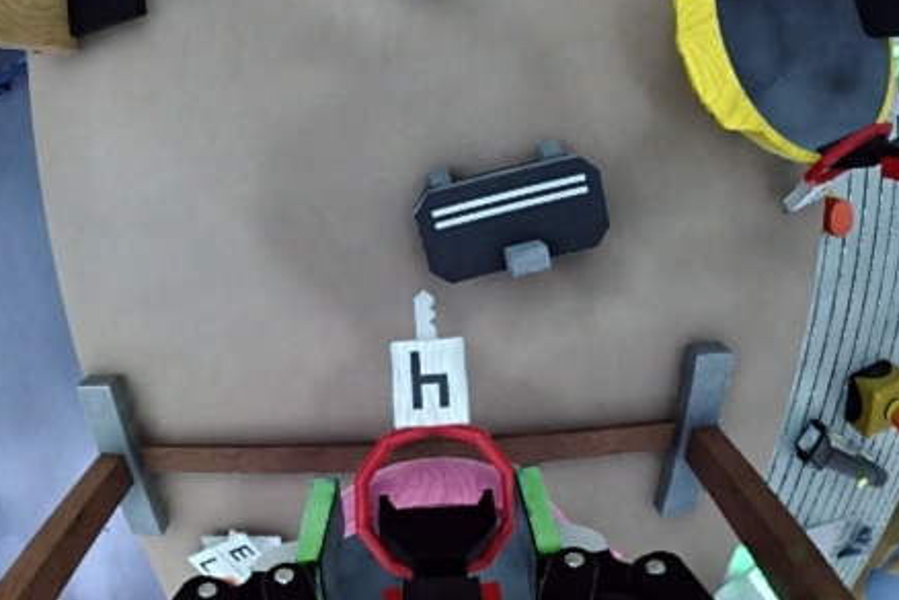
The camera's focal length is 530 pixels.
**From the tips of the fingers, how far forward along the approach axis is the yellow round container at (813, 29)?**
16.8 cm

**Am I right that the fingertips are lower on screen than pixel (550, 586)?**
no

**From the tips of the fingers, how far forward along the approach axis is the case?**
15.9 cm

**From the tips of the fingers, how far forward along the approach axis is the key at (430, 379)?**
7.1 cm

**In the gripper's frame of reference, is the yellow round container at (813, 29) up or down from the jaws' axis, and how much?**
up 21.8 cm

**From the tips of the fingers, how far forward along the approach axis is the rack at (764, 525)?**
6.3 cm

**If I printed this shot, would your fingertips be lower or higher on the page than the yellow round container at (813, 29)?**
lower

